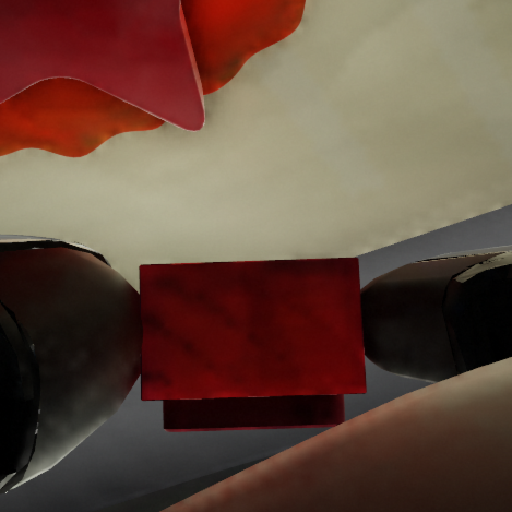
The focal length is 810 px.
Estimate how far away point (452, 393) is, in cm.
2.8
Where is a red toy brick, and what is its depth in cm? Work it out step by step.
Pixel: (207, 355)
Opposite edges: (141, 349), (363, 341)
Size in pixels = √((363 - 141)² + (349 - 341)²) = 222 px
Real size ≈ 3.2 cm
Distance = focal length · real size / size in pixels = 810 · 3.2 / 222 = 11.7 cm
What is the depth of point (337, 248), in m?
0.187
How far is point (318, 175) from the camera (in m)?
0.170
